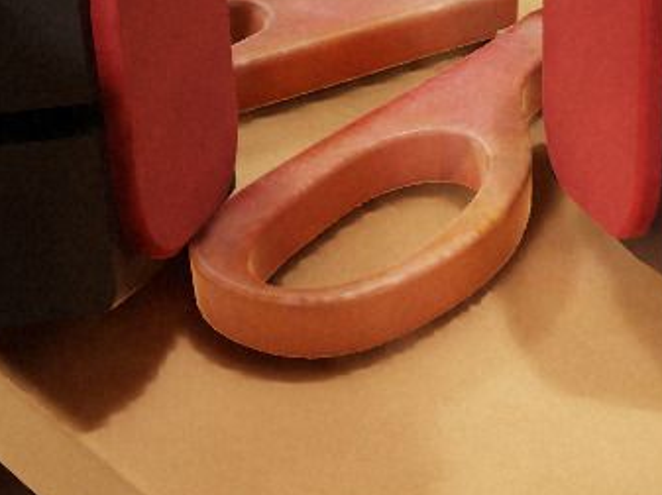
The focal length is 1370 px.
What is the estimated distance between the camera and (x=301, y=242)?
0.16 m

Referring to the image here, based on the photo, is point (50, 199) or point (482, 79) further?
point (482, 79)

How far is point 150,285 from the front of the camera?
15.7 cm

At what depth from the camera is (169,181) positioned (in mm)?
137

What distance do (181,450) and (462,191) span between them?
5.3 centimetres

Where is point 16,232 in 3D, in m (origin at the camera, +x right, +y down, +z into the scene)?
(-0.028, -0.001, 0.127)

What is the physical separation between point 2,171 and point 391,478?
0.149 ft

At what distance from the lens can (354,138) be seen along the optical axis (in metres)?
0.16

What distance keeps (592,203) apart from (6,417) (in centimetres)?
6.7

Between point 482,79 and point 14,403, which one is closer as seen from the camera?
point 14,403

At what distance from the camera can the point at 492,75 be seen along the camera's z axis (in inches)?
6.86

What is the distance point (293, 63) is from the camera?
18.5cm

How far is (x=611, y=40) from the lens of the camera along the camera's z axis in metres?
0.13

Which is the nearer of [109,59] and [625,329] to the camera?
[109,59]

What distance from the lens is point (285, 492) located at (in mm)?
129

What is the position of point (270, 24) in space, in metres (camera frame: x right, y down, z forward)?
(-0.008, -0.030, 0.190)

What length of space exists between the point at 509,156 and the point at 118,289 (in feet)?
0.17
